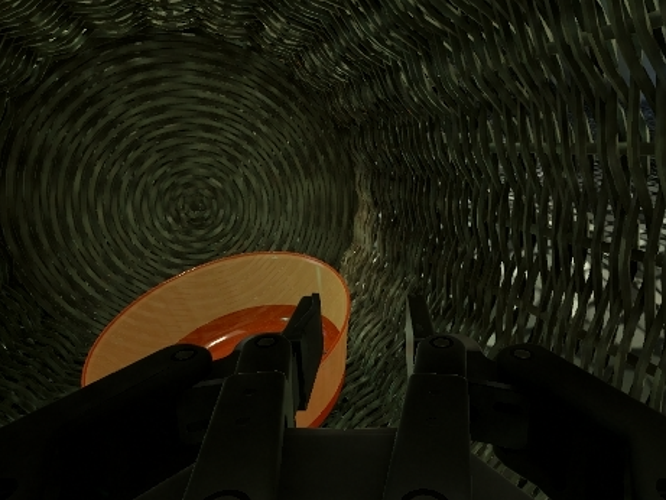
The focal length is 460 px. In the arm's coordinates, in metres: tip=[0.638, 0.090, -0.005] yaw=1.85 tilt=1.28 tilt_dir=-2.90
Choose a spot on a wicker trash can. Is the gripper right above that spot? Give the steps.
Wicker trash can: at (175, 166)
Where the gripper would land: (342, 460)
Error right in the picture ~ -0.105 m
Error up in the picture ~ 0.103 m
Picture right, in the arm's axes = (cos(yaw), sin(yaw)) = (cos(1.85), sin(1.85)) = (-0.276, 0.961)
Picture up, in the arm's axes = (-sin(yaw), cos(yaw)) = (-0.961, -0.276)
Move = error right * picture right + error up * picture up = -0.105 * (-0.276, 0.961) + 0.103 * (-0.961, -0.276) = (-0.070, -0.129) m
Goal = tip + move = (0.638, 0.090) + (-0.070, -0.129) = (0.568, -0.039) m
Distance to move = sqrt((-0.070)**2 + (-0.129)**2) = 0.147 m
Lined up (within 0.02 m)? 0.147 >= 0.02, so no
